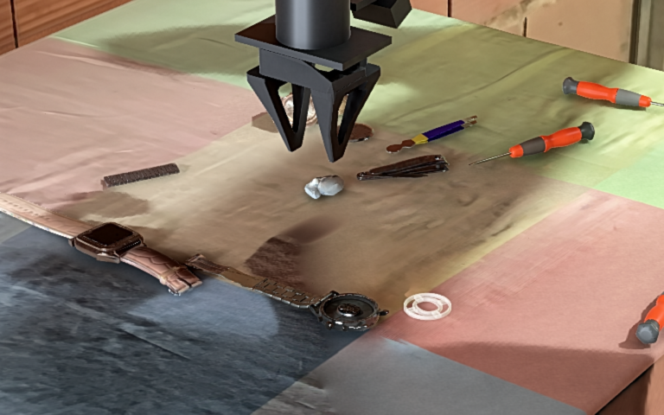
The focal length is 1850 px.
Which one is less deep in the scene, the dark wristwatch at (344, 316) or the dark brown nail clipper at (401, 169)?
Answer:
The dark wristwatch
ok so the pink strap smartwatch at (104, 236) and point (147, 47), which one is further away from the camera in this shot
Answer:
Point (147, 47)
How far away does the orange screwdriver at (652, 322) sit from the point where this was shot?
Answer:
1.34 m
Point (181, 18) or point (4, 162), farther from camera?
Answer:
Point (181, 18)
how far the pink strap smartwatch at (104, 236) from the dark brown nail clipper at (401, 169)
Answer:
0.27 m
